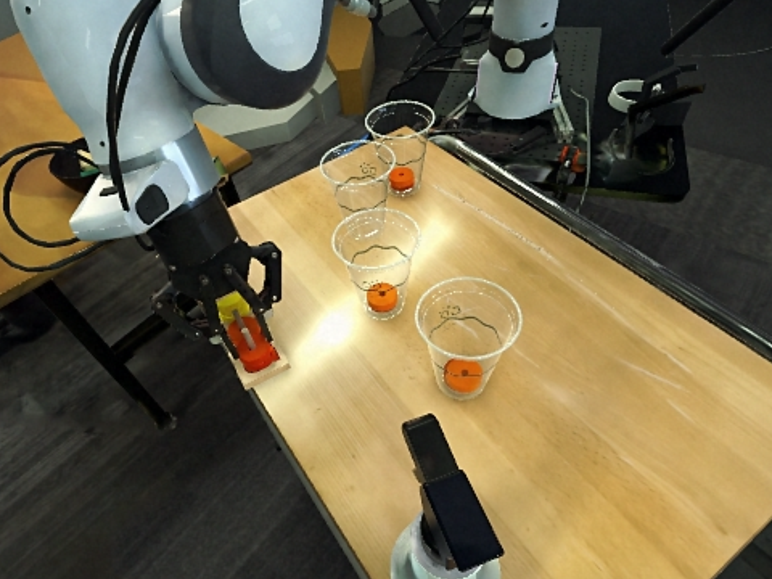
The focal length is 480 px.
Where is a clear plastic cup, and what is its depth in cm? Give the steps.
Pixel: (484, 319)
Opposite edges: (454, 278), (489, 375)
Size in the image = √((489 − 454)² + (375 − 278)²) = 103 px
Real size ≈ 9.8 cm
Distance from the camera = focal length × real size ÷ size in the image = 480 × 9.8 ÷ 103 = 45.7 cm
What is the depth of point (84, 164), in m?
1.056
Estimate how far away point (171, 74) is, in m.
0.377
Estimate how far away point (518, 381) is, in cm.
50.7
